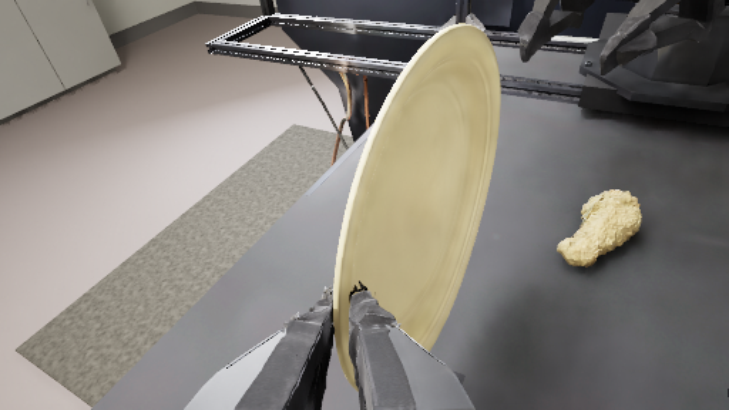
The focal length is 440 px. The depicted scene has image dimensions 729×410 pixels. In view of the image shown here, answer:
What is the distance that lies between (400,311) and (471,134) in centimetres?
11.2

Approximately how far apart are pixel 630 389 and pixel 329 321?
9.55 inches

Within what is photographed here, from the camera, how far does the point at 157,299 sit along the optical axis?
1332 mm

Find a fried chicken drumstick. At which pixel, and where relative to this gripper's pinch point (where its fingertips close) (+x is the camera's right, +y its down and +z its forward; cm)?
(608, 219), offset (20.4, -2.0, 19.6)

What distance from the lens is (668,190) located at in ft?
1.360

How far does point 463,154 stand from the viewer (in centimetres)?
26.4

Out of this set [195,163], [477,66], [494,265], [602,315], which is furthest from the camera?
[195,163]

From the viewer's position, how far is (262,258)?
1.296 feet

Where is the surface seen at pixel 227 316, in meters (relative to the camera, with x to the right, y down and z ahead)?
(-0.110, 0.089, 0.349)

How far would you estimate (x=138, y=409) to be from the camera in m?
0.296

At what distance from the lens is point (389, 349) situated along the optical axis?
4.31 inches

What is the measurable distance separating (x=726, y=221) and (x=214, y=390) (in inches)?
17.64

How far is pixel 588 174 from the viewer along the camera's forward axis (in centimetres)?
44.4

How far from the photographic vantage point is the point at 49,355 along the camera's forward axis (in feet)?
3.982

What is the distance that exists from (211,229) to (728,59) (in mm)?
1462

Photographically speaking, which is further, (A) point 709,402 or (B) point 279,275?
(B) point 279,275

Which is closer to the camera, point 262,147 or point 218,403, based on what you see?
point 218,403

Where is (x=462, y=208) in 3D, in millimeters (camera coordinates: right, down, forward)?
(63, 2, 283)

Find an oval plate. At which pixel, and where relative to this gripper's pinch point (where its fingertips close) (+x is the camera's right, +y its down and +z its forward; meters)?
[410, 221], offset (0.029, -0.024, 0.061)
